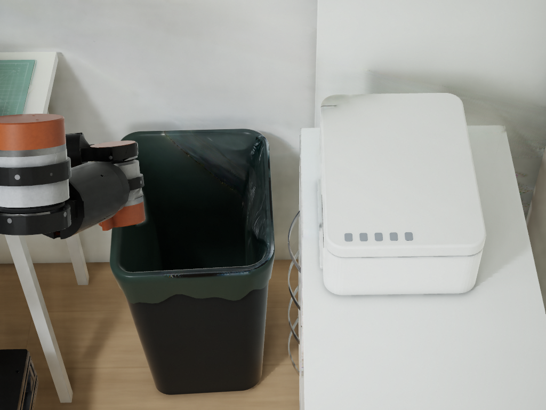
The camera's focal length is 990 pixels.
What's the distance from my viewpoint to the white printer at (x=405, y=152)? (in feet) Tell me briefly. Approximately 6.5ft.
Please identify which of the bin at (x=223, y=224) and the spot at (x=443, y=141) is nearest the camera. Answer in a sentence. The spot at (x=443, y=141) is closer to the camera.
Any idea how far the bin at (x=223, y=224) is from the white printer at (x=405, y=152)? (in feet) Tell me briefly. 2.5ft or so.
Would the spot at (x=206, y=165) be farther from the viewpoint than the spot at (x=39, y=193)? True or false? true
